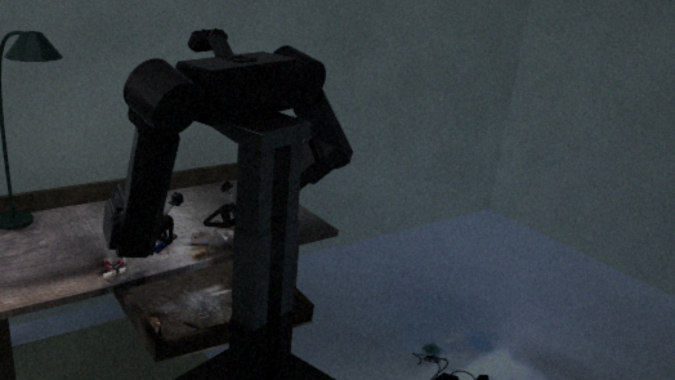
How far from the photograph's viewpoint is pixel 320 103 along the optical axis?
161.2 centimetres

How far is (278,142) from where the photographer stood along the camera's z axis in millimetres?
1335

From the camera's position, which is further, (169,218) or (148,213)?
(169,218)

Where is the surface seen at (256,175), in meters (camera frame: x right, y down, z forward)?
(-0.172, -0.030, 1.342)

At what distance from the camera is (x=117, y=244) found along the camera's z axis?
142.4 centimetres

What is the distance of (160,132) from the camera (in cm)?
124.0

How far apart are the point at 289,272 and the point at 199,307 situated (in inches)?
19.01

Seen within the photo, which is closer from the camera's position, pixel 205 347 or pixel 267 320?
pixel 267 320

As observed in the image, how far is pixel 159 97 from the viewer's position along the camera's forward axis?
1.189 metres

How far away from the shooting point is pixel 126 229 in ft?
4.520

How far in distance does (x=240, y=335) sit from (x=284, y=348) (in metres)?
0.143

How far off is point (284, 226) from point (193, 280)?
0.673 m

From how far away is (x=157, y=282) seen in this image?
1963 millimetres

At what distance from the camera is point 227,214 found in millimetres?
1900

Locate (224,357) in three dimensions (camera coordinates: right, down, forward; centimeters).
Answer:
(-34.7, 51.6, 192.9)

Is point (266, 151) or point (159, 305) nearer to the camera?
point (266, 151)

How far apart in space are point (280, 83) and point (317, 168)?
1.544 feet
